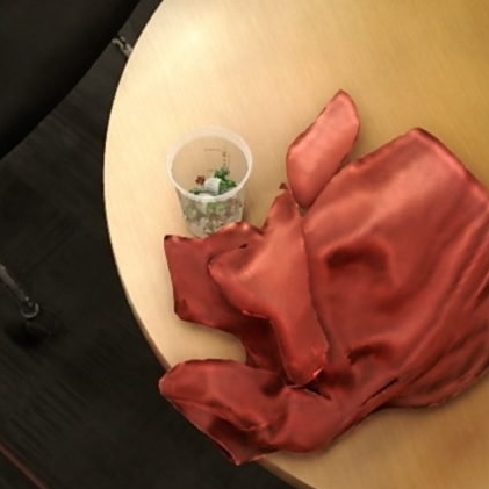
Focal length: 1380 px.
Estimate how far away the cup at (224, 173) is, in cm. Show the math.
Physical size ≈ 8.7 cm
Opposite edges: (176, 192), (251, 163)
Apparent size = sqrt((251 - 176)^2 + (192 - 163)^2) = 80 px
Depth = focal length * physical size / apparent size = 1380 * 8.7 / 80 = 150.1 cm
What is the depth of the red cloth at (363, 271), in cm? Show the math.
Physical size ≈ 41.9 cm
Opposite edges: (188, 418), (477, 177)
Apparent size = sqrt((477 - 188)^2 + (418 - 177)^2) = 376 px
Depth = focal length * physical size / apparent size = 1380 * 41.9 / 376 = 153.8 cm
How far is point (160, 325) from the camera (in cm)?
152.0
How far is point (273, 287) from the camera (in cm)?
144.4
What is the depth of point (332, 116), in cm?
159.3
